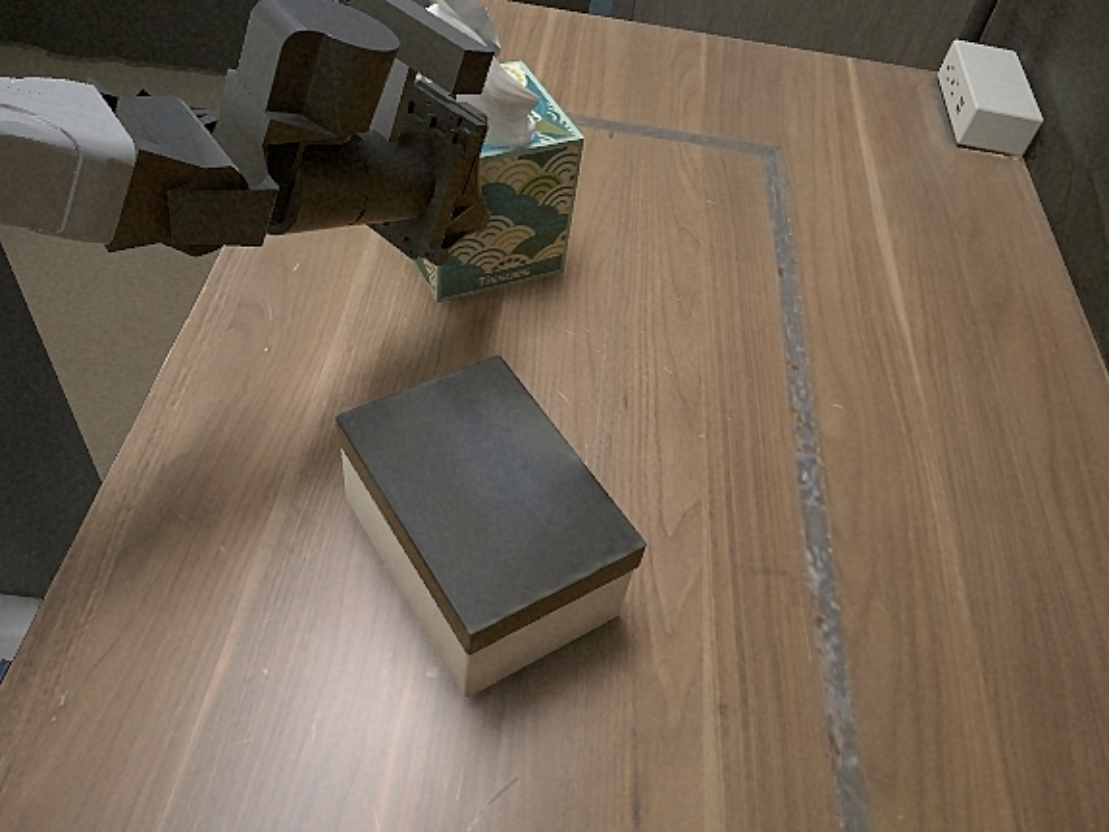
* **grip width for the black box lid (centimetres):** 11.6
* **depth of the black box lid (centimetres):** 56.2
